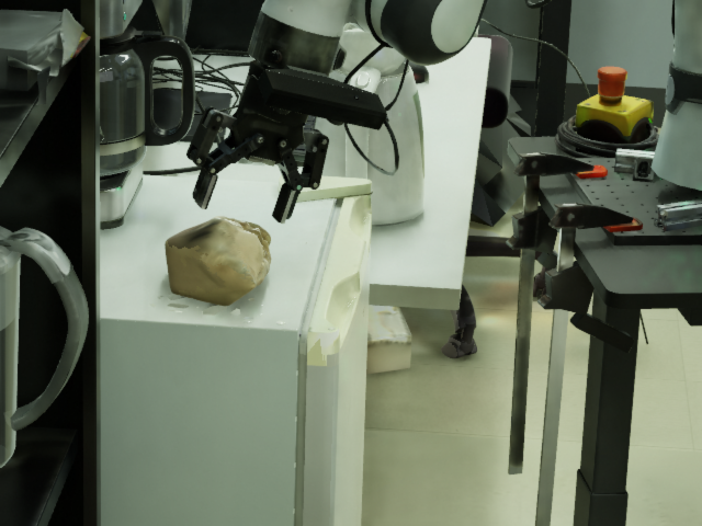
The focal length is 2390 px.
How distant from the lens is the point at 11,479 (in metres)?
2.403

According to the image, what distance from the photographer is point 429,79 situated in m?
3.879

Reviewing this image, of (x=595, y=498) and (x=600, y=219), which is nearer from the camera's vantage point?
(x=600, y=219)

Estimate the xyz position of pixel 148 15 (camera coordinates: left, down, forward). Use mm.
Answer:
(335, -409, 3948)

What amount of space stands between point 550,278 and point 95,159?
0.685m

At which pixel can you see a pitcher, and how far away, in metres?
(9, 343), 2.375 metres

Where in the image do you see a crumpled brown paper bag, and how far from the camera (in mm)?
[234,246], 2533 mm

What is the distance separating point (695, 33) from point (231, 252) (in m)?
0.694

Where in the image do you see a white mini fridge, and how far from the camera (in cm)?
(329,358), 248.9 cm

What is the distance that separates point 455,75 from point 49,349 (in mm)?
1552

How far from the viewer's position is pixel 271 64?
2.427 m

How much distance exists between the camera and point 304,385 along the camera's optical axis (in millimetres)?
2507

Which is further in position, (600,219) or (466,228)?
(466,228)

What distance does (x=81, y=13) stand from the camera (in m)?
2.334

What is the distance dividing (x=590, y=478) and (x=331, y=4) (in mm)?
904

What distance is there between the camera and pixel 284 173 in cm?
251.9

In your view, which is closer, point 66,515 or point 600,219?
point 66,515

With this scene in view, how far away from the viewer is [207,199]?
8.115 feet

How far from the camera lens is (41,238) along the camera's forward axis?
2.350m

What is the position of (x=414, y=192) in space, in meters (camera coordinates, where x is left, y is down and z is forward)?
(-0.085, -0.095, 3.197)
